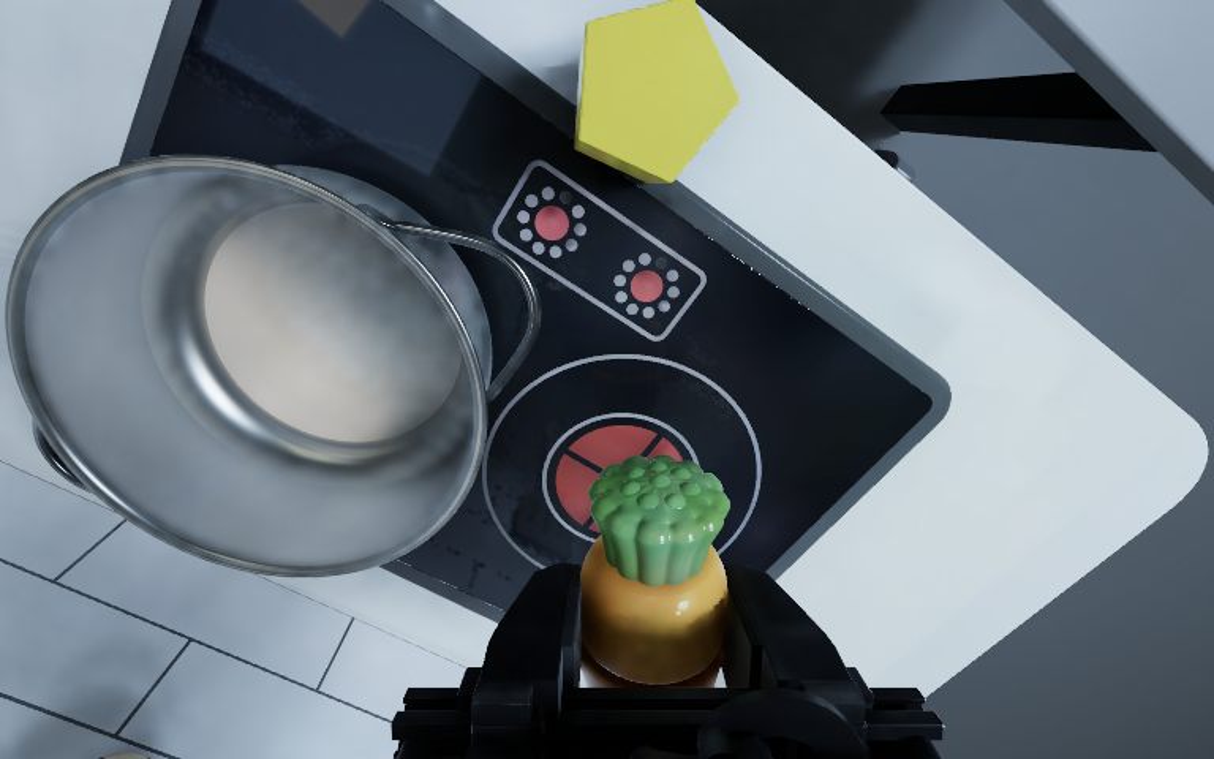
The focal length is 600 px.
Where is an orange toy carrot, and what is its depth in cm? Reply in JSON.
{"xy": [663, 638], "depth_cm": 12.7}
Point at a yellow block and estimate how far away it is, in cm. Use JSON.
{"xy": [647, 109], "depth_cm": 14.0}
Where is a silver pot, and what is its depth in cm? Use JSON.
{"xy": [339, 329], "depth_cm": 20.3}
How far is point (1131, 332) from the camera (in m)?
0.798
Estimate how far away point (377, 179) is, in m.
0.183
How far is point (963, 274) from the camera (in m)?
0.200
